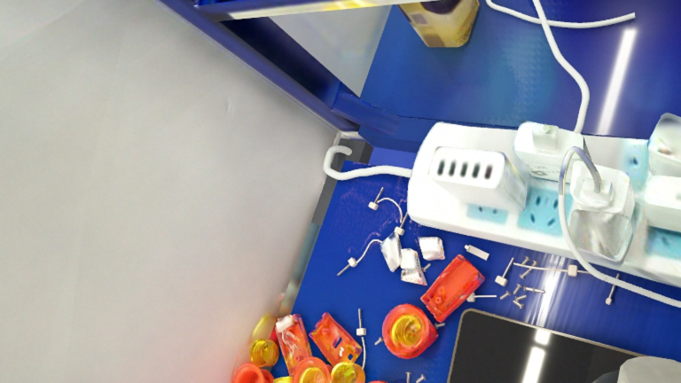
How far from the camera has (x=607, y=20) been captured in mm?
383

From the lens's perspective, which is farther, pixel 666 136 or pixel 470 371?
pixel 470 371

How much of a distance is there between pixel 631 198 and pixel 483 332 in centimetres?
14.4

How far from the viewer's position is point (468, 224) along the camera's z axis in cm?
37.6

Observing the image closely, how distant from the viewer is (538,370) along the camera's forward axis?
32.8cm

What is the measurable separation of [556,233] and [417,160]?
0.136 meters

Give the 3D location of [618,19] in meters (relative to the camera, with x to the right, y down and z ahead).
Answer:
(0.230, -0.143, 0.378)

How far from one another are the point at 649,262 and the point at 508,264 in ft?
0.319

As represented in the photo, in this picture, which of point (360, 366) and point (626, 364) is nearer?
point (626, 364)

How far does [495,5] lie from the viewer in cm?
45.0

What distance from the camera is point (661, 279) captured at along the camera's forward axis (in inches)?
11.89

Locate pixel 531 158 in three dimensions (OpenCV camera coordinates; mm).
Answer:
(131, -23, 314)

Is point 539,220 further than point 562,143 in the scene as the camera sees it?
Yes

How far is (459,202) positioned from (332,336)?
17.8 centimetres

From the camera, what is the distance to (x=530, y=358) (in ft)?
1.093

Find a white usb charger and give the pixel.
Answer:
(497, 180)

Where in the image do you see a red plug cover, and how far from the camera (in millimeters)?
[328, 335], 444 millimeters

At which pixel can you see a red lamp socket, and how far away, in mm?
(403, 328), 403 mm

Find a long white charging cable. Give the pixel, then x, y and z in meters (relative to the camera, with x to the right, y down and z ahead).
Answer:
(589, 268), at (0.149, 0.046, 0.273)

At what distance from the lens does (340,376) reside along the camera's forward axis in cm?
42.2

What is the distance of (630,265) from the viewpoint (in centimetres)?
30.7
